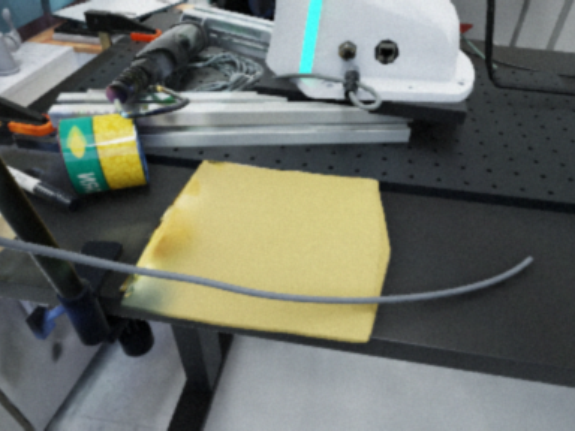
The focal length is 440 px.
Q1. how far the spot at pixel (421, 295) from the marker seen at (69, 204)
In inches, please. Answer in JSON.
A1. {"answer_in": 11.3}

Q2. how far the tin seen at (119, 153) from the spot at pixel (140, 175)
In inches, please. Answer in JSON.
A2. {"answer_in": 1.0}

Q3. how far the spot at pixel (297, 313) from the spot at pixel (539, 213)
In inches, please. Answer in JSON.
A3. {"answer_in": 10.0}

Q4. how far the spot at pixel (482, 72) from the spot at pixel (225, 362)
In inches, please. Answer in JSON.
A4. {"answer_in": 32.8}

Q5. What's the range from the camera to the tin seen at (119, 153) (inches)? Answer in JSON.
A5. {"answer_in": 14.2}

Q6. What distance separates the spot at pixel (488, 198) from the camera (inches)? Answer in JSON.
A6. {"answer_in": 15.3}

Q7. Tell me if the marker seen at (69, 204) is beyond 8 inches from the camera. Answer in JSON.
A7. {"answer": true}

